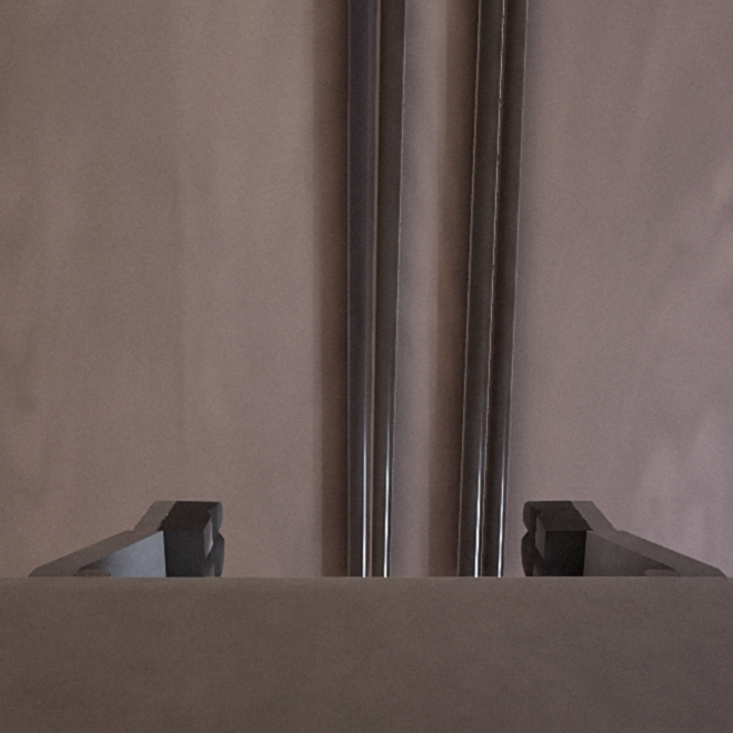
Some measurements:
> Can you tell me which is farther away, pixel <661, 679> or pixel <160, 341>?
pixel <160, 341>
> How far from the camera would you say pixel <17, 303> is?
25.8 cm
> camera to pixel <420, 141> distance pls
24.8 cm
